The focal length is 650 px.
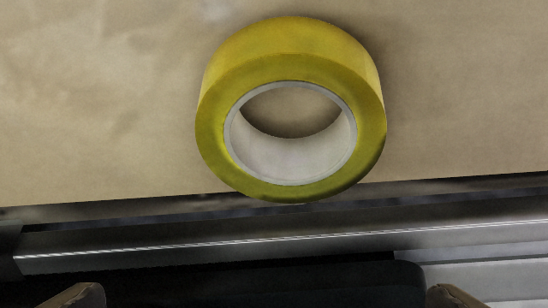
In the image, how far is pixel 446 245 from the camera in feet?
0.676

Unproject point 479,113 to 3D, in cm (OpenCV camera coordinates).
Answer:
(5.6, -1.1, 17.6)

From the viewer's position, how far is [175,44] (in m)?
0.164

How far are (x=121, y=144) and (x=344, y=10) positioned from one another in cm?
7.5

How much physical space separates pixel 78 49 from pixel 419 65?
0.087 m

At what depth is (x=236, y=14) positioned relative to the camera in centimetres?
15.9

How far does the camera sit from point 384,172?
0.626 ft

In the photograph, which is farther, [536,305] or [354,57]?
[536,305]

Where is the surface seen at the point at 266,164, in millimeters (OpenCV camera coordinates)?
(-2, 3, 172)

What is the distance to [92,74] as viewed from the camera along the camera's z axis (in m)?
0.171

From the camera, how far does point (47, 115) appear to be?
0.180 m

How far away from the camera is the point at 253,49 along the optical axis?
14.9 cm

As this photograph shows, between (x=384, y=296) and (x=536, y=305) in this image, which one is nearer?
(x=384, y=296)

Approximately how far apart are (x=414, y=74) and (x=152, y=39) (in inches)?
2.67

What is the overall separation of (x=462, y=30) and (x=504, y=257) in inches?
3.45

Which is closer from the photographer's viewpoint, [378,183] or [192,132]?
[192,132]

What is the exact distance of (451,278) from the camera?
0.217m
